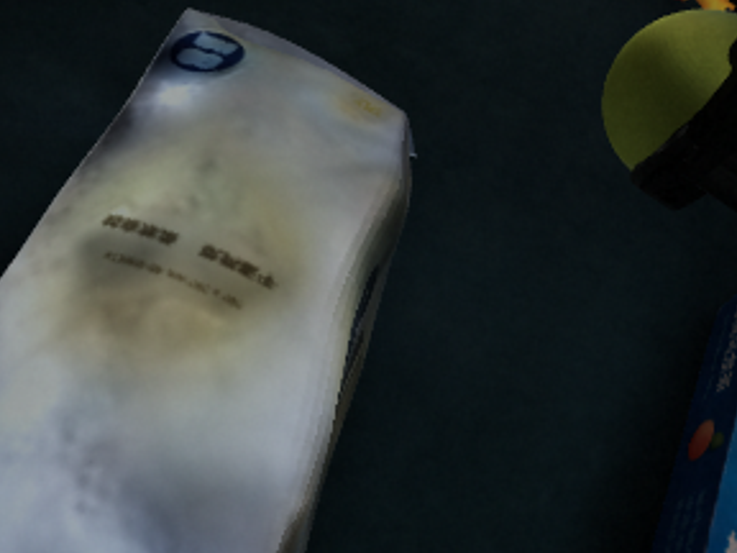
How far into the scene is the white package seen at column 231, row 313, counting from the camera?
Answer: 0.192 meters
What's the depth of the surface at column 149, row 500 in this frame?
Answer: 0.172 meters
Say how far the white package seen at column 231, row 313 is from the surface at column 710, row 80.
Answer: 0.160 meters
